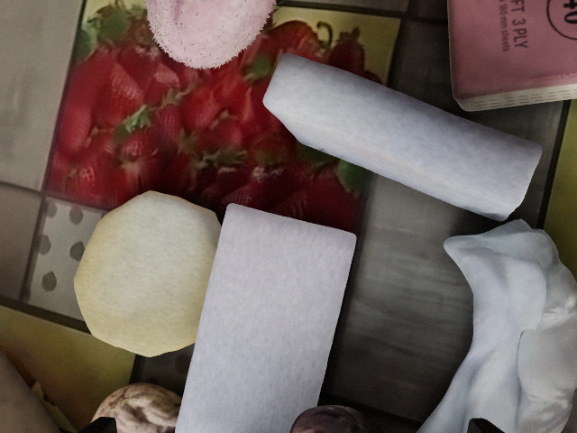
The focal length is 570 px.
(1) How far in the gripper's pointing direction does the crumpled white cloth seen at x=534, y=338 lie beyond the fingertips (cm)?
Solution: 7.2
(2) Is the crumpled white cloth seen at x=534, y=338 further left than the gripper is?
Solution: No.
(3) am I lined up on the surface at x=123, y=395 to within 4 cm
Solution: No.
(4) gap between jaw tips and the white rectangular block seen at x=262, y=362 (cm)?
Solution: 10.6
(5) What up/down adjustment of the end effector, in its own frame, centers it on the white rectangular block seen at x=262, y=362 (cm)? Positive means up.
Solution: -4.9
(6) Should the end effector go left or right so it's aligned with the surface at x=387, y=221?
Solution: right
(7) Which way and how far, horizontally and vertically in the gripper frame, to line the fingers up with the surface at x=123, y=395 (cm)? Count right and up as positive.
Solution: -7.2, -7.5
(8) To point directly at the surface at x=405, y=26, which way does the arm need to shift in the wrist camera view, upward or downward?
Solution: up
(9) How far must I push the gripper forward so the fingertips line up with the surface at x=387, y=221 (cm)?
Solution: 13.0
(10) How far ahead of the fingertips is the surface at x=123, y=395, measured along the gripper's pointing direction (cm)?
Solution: 10.6
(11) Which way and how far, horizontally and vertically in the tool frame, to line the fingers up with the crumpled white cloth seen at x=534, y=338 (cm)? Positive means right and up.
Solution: 7.7, -2.5
